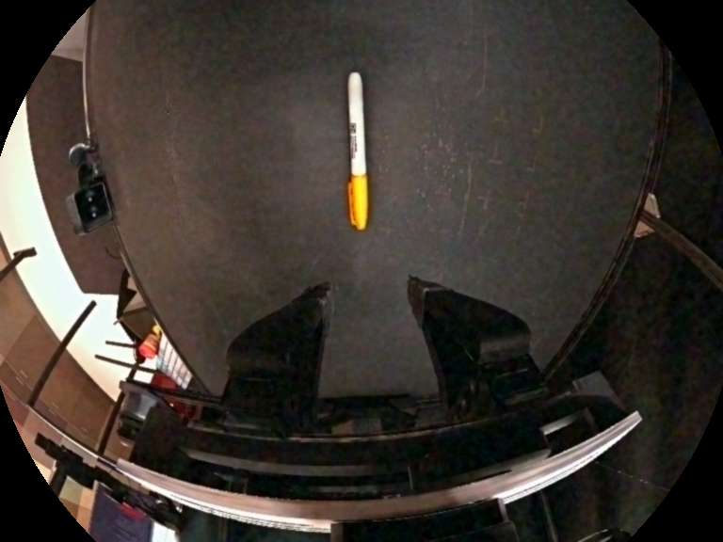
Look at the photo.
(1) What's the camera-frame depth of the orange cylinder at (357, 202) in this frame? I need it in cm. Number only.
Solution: 22.2
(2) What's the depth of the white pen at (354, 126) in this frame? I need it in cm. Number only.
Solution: 18.5
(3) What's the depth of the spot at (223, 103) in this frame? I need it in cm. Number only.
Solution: 16.9
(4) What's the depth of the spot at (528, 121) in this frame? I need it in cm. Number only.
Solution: 19.0
